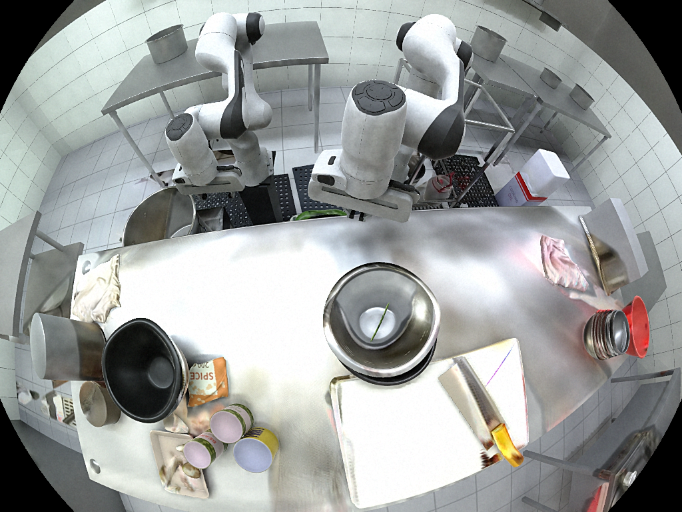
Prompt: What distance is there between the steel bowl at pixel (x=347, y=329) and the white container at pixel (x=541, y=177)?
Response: It's about 169.5 cm.

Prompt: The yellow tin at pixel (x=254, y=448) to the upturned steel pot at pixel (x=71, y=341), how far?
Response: Straight line: 49.6 cm.

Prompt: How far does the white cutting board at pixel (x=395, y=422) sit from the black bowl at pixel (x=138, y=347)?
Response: About 58.9 cm.

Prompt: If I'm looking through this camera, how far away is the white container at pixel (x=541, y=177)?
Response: Depth: 128.0 cm.

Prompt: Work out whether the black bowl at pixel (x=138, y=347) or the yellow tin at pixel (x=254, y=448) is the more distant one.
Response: It would be the black bowl.

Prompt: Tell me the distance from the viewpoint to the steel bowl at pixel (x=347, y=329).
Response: Its depth is about 47.0 cm.

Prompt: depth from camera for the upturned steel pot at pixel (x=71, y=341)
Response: About 32.9 cm from the camera.

